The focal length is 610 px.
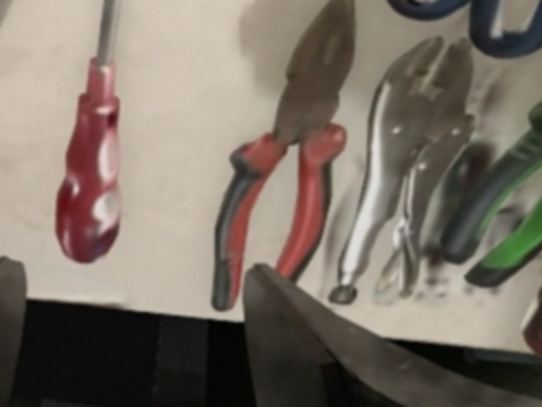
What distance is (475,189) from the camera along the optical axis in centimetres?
33.8

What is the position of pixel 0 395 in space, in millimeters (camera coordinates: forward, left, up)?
(118, 54, -39)

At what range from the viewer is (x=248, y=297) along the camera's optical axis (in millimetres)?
143

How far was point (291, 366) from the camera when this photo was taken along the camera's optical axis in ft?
0.344

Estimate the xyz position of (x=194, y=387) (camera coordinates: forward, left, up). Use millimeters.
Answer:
(519, 66, -150)

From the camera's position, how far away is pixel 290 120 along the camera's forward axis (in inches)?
12.09

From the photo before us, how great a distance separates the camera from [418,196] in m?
0.342

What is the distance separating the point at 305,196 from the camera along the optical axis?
33.2 centimetres

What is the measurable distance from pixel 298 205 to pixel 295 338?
0.237m

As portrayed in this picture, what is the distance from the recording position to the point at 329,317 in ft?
0.350

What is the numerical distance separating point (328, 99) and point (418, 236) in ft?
0.328

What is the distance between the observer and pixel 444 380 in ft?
0.274
